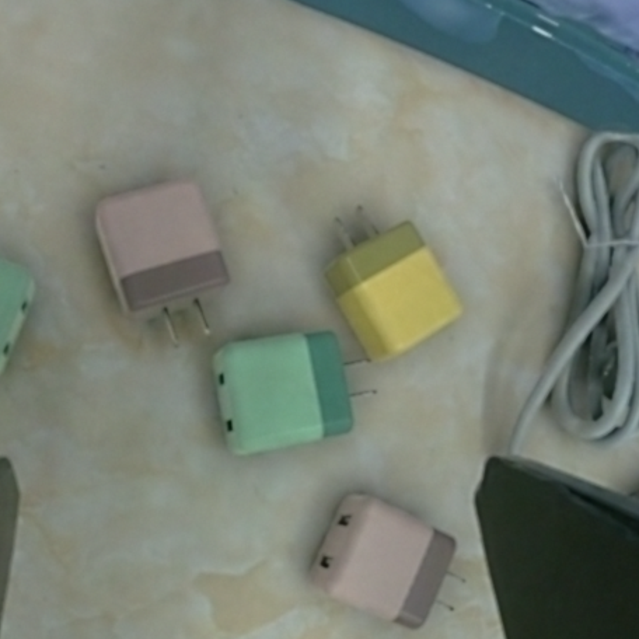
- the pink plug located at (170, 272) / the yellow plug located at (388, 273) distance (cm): 8.8
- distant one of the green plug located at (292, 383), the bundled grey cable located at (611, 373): bundled grey cable
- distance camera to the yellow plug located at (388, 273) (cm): 28.2
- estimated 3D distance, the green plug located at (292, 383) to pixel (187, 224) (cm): 7.2
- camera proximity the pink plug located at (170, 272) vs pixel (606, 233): pink plug located at (170, 272)
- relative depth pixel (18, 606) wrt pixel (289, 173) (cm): -7.6
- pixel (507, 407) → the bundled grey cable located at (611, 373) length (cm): 5.7
